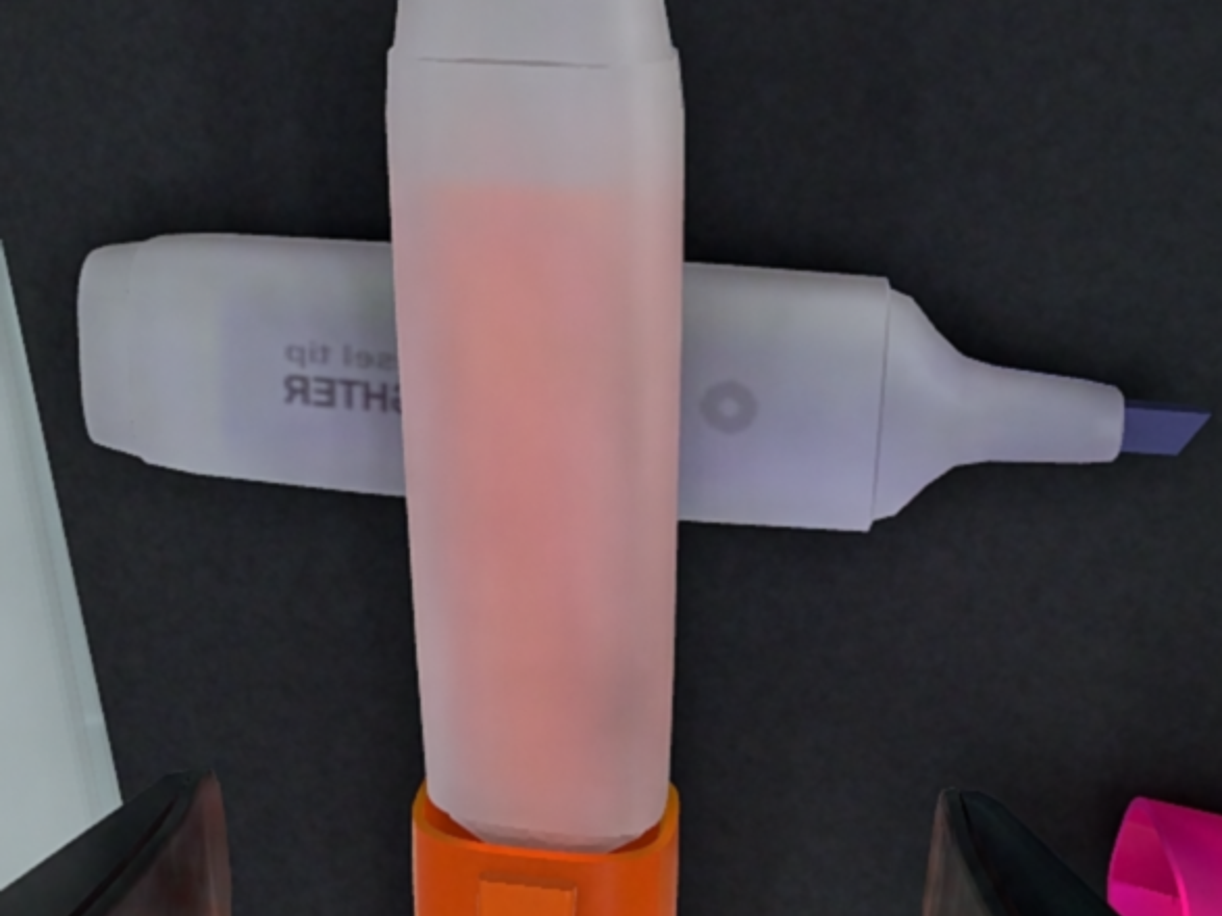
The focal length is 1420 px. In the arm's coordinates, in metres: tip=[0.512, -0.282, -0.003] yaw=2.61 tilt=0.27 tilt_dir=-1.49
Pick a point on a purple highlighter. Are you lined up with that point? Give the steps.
Purple highlighter: at (790, 431)
Spot straight below the gripper: (638, 675)
Gap right in the image ≈ 0.012 m
Gap up in the image ≈ 0.021 m
Image right, in the arm's axes = (cos(yaw), sin(yaw)) = (cos(2.61), sin(2.61)) = (-0.862, 0.507)
Image up, in the arm's axes = (-sin(yaw), cos(yaw)) = (-0.507, -0.862)
Move = gap right · image right + gap up · image up = 0.012 · (-0.862, 0.507) + 0.021 · (-0.507, -0.862) = (-0.021, -0.012) m
Target = tip + move = (0.512, -0.282) + (-0.021, -0.012) = (0.491, -0.294) m
Distance to move = √((-0.021)² + (-0.012)²) = 0.024 m
Lined up (within 0.02 m)? 0.024 ≥ 0.02, so no
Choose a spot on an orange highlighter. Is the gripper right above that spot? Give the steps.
Orange highlighter: at (523, 205)
Spot straight below the gripper: (638, 675)
Gap right in the image ≈ -0.009 m
Gap up in the image ≈ 0.042 m
Image right, in the arm's axes = (cos(yaw), sin(yaw)) = (cos(2.61), sin(2.61)) = (-0.862, 0.507)
Image up, in the arm's axes = (-sin(yaw), cos(yaw)) = (-0.507, -0.862)
Move = gap right · image right + gap up · image up = -0.009 · (-0.862, 0.507) + 0.042 · (-0.507, -0.862) = (-0.014, -0.041) m
Target = tip + move = (0.512, -0.282) + (-0.014, -0.041) = (0.498, -0.323) m
Distance to move = √((-0.014)² + (-0.041)²) = 0.043 m
Lined up (within 0.02 m)? 0.043 ≥ 0.02, so no
